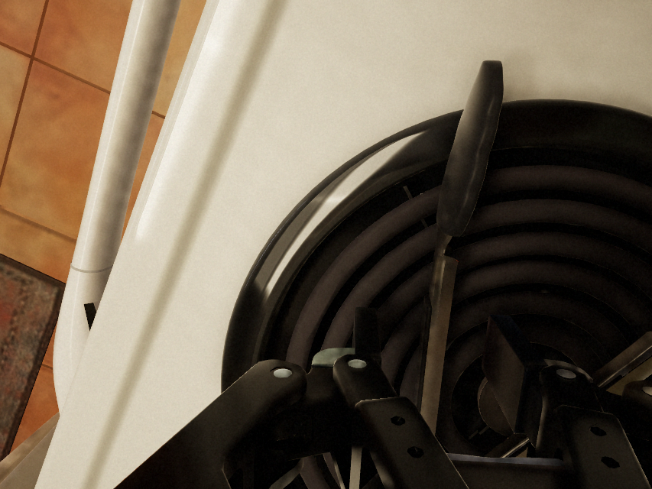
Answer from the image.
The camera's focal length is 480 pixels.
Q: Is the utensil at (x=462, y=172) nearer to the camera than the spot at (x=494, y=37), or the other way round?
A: the utensil at (x=462, y=172)
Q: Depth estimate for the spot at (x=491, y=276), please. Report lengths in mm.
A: approximately 177 millimeters
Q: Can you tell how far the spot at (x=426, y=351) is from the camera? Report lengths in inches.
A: approximately 6.6 inches
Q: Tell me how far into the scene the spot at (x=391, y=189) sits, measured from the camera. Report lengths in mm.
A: approximately 188 millimeters
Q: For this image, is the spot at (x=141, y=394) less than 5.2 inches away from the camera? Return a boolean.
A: false
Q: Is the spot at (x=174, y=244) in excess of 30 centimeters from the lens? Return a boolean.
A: false
